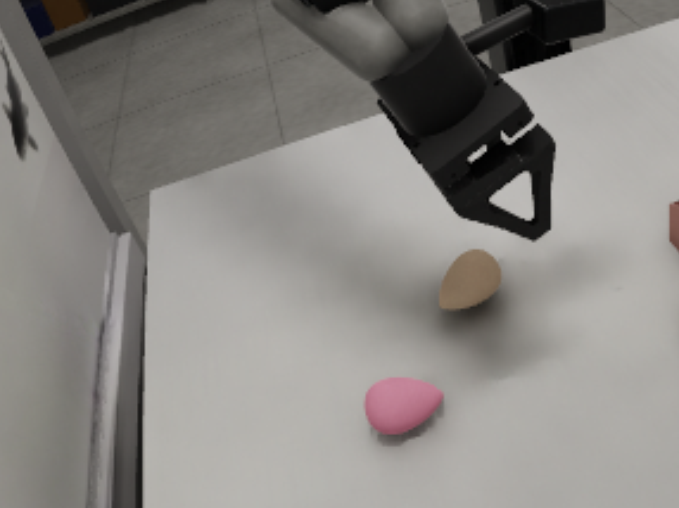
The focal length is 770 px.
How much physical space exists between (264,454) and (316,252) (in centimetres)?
21.5

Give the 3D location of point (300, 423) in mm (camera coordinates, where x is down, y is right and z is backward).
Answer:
(125, -28, -556)

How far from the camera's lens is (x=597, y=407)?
0.494m

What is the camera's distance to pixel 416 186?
72.8 cm

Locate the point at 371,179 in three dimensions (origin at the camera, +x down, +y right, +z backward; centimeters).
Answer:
(-7.4, 3.2, -75.7)

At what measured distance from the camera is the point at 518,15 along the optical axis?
409 millimetres

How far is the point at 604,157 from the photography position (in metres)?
0.681

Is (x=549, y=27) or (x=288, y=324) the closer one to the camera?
(x=549, y=27)

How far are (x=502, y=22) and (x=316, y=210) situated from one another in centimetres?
36.3

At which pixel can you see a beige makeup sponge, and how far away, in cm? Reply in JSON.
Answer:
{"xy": [459, 281], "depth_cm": 57.4}

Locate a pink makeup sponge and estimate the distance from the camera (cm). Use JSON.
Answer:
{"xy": [392, 414], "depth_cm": 50.2}

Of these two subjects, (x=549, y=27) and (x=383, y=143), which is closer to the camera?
(x=549, y=27)

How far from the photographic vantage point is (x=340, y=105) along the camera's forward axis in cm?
237.2

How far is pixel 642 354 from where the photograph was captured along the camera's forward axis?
20.18 inches

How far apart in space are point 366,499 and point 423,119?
252 mm

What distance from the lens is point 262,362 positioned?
61.3cm

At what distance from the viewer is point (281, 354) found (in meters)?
0.613

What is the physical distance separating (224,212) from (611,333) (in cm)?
41.6

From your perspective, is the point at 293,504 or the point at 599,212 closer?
the point at 293,504
